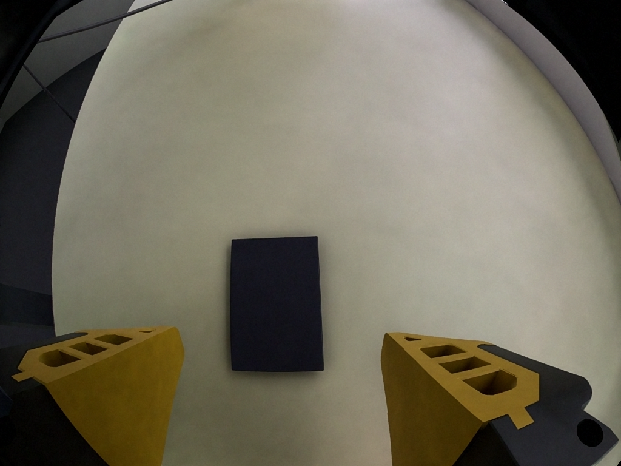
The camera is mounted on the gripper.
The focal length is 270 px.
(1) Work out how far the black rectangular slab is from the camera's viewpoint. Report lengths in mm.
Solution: 128 millimeters
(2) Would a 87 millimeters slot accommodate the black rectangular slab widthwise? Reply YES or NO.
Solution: YES
